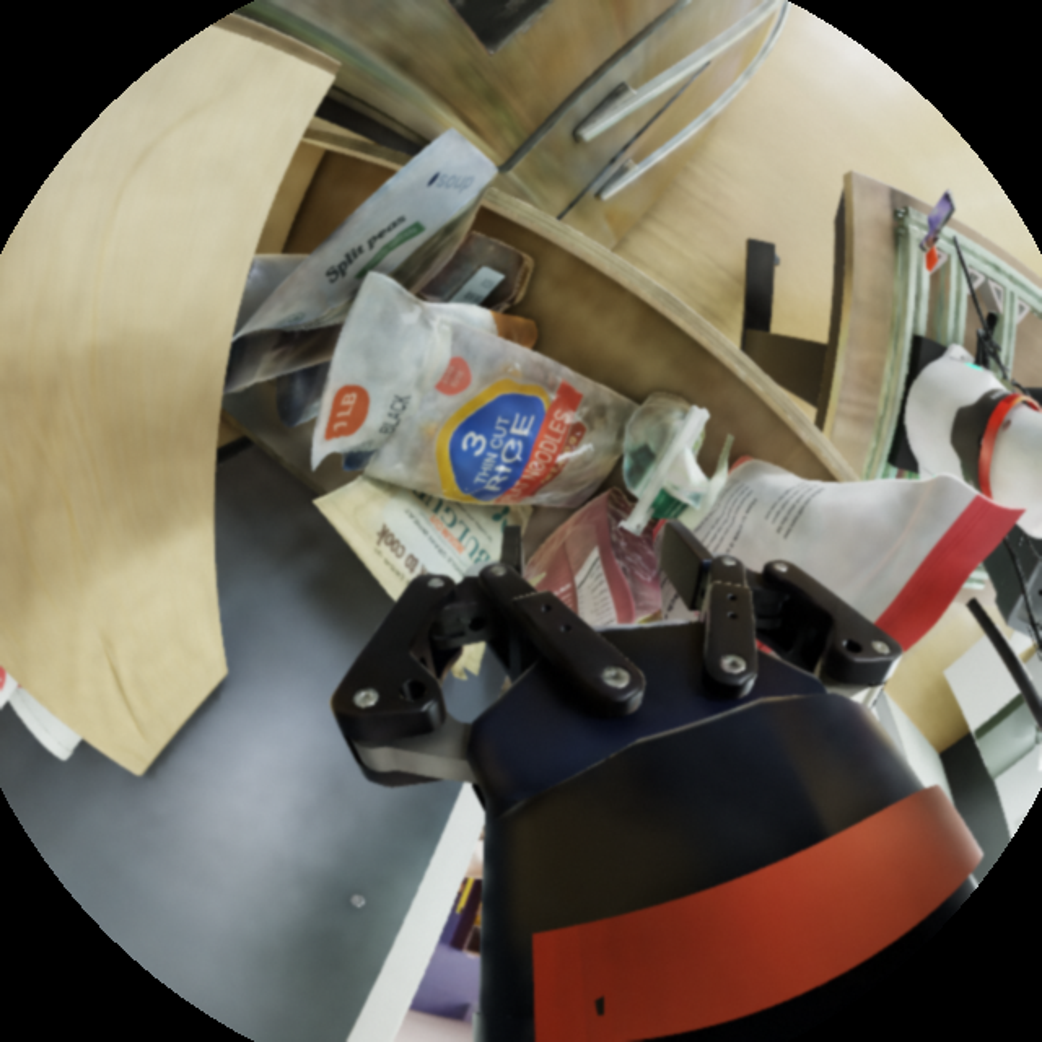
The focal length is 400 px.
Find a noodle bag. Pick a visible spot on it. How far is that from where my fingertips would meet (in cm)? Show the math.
Where the fingertips would meet: pixel (592, 539), depth ≈ 17.1 cm
Noodle bag: pixel (481, 425), depth ≈ 28.0 cm
Forward = object depth - fingertip depth = 28.0 - 17.1 = 10.9 cm
Right of the fingertips ≈ -5.9 cm
Down from the fingertips ≈ -7.6 cm
Total distance = √(forward² + right² + down²) = √(10.9² + (-5.9)² + (-7.6)²) = 14.5 cm
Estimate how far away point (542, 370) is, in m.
0.284
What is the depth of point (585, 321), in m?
0.327
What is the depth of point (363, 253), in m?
0.162
